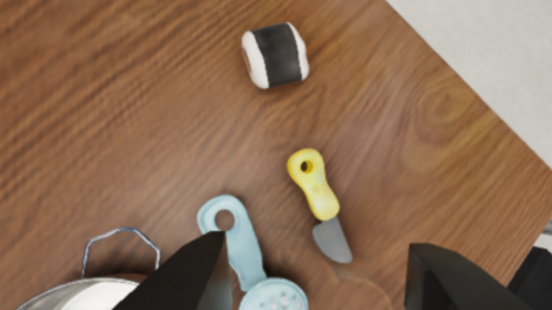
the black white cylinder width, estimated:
1.4 inches
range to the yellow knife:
7.2 inches
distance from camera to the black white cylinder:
6.4 inches
